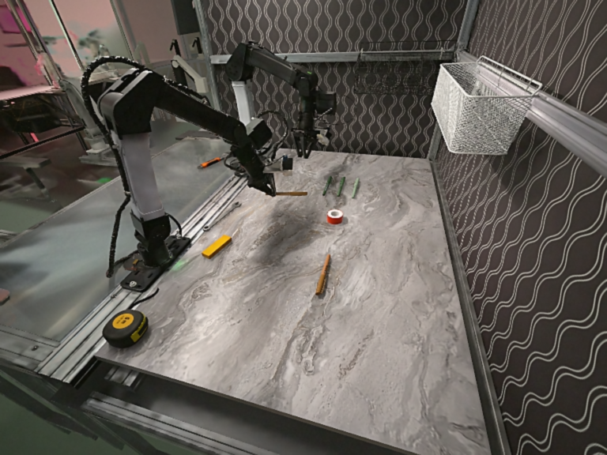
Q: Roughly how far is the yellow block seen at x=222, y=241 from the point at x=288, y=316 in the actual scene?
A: 312 mm
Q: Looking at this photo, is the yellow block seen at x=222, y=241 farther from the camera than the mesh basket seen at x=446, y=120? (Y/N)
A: Y
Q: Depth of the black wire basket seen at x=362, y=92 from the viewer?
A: 1067 mm
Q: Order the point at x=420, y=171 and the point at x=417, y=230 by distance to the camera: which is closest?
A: The point at x=417, y=230
